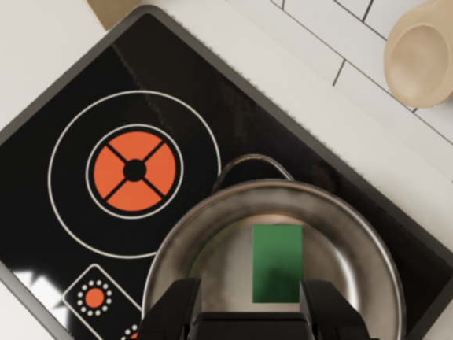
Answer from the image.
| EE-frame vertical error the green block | up: 0.6 cm |
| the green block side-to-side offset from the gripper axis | right: 0.8 cm |
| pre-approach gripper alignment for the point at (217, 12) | left: 2.6 cm, then up: 13.4 cm |
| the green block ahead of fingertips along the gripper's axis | 4.2 cm |
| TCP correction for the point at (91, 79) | left: 10.8 cm, then up: 8.8 cm |
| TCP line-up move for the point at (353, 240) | right: 5.4 cm, then up: 0.4 cm |
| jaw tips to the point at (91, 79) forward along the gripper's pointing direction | 12.8 cm |
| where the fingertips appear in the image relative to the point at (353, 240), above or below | below |
